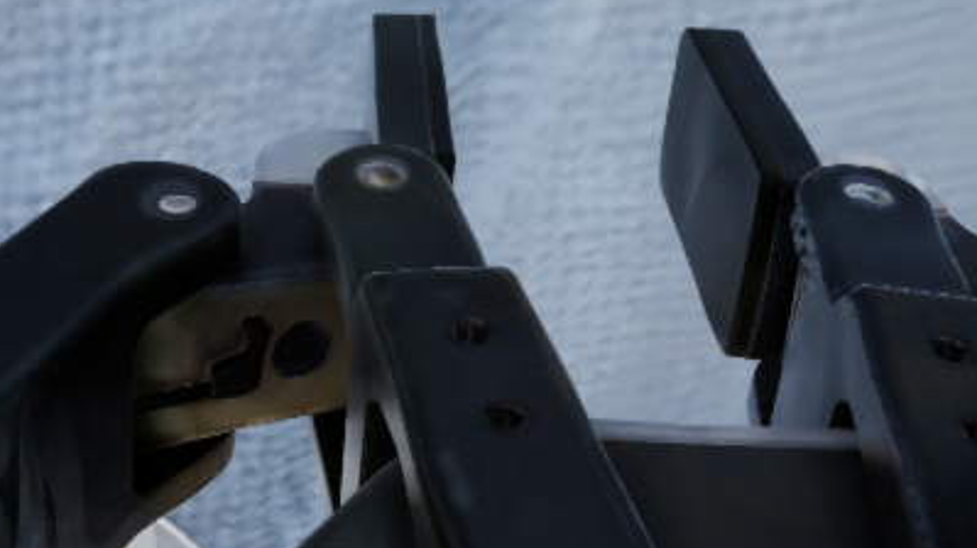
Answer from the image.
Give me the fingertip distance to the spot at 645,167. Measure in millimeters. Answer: Around 93 millimeters.
